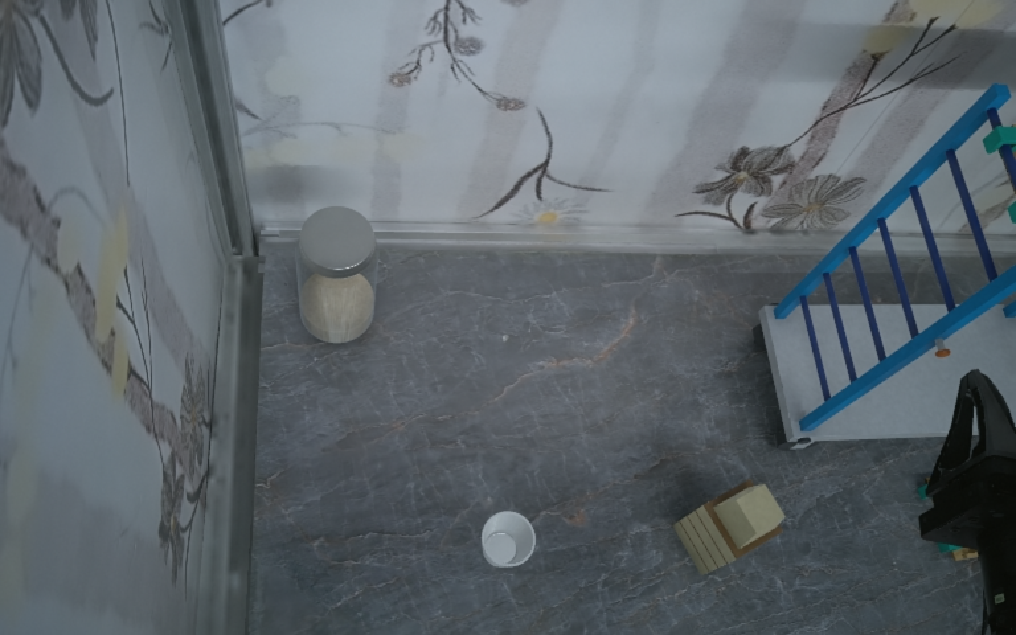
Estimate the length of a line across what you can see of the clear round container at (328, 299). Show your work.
Real span ≈ 6.6 cm
Edge pixels: (297, 290), (375, 290)
Apparent span = 375 - 297 = 78 px
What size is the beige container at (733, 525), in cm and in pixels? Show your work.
Real span ≈ 4.9 cm
Edge pixels: (727, 491), (759, 545)
Apparent span = √((759 - 727)² + (545 - 491)²) = 63 px
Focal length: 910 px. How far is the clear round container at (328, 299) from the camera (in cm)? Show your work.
Depth = focal length × real span / apparent span = 910 × 6.6 / 78 = 77.0 cm
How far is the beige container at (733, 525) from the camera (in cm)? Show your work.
Depth = focal length × real span / apparent span = 910 × 4.9 / 63 = 70.8 cm
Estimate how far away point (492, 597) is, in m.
0.774
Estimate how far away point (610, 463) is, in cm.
84.3
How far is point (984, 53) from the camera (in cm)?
79.4
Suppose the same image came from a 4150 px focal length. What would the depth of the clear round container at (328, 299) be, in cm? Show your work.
Depth = focal length × real span / apparent span = 4150 × 6.6 / 78 = 351.2 cm
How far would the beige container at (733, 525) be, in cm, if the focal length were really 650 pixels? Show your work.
Depth = focal length × real span / apparent span = 650 × 4.9 / 63 = 50.6 cm
